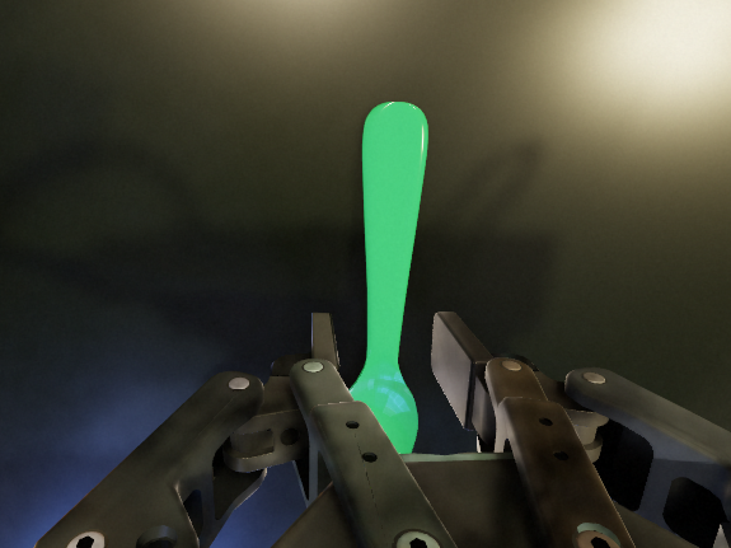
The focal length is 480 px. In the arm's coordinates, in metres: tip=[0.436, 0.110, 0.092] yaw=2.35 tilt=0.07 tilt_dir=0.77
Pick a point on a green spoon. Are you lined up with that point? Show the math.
Green spoon: at (387, 182)
Where the gripper would land: (376, 319)
Gap right in the picture ≈ 0.001 m
Gap up in the picture ≈ 0.051 m
Picture right, in the arm's axes = (cos(yaw), sin(yaw)) = (cos(2.35), sin(2.35)) = (-0.703, 0.711)
Picture up, in the arm's axes = (-sin(yaw), cos(yaw)) = (-0.711, -0.703)
Move = gap right · picture right + gap up · picture up = 0.001 · (-0.703, 0.711) + 0.051 · (-0.711, -0.703) = (-0.037, -0.035) m
Target = tip + move = (0.436, 0.110) + (-0.037, -0.035) = (0.399, 0.075) m
Length of the move = √((-0.037)² + (-0.035)²) = 0.051 m
Lined up (within 0.02 m)? 0.051 ≥ 0.02, so no
